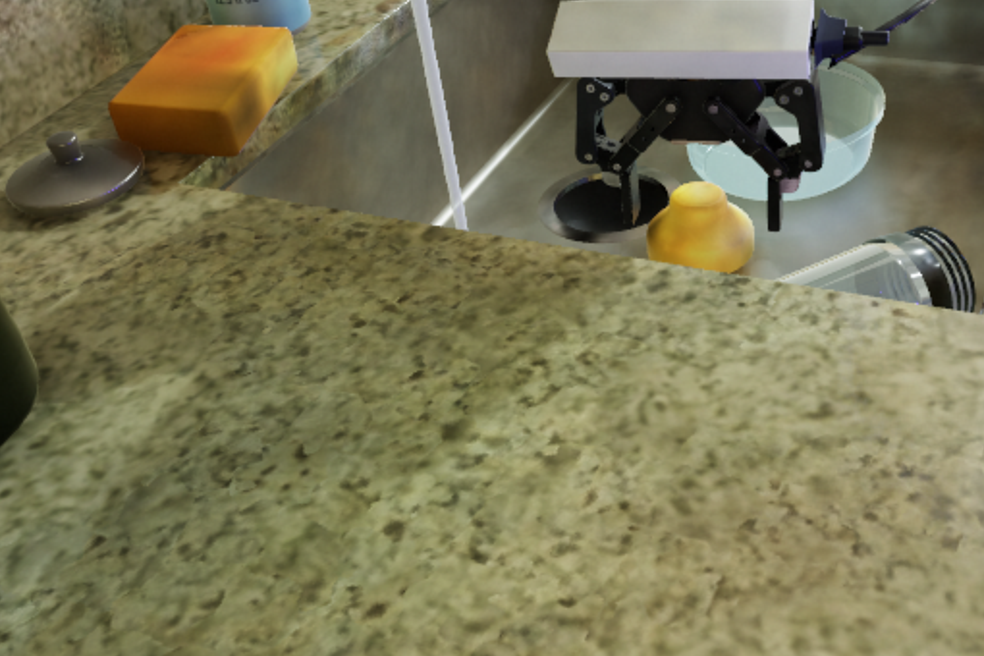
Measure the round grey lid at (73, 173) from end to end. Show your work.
True size: about 6.8 cm
Edges: (11, 173), (142, 173)
Size in the image = 142 - 11 = 131 px
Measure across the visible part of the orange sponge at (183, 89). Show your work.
True size: about 8.2 cm
Edges: (123, 87), (281, 93)
Size in the image = sqrt((281 - 123)^2 + (93 - 87)^2) = 158 px
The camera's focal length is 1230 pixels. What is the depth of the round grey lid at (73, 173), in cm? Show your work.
Distance = focal length * true size / size in the image = 1230 * 6.8 / 131 = 63.8 cm
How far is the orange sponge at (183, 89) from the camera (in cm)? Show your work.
Distance = focal length * true size / size in the image = 1230 * 8.2 / 158 = 63.8 cm
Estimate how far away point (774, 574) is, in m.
0.38
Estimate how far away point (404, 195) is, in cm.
81.1
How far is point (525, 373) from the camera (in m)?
0.47
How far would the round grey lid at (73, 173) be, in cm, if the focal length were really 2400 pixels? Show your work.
Distance = focal length * true size / size in the image = 2400 * 6.8 / 131 = 124.6 cm
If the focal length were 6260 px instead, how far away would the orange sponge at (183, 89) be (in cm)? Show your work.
Distance = focal length * true size / size in the image = 6260 * 8.2 / 158 = 324.9 cm
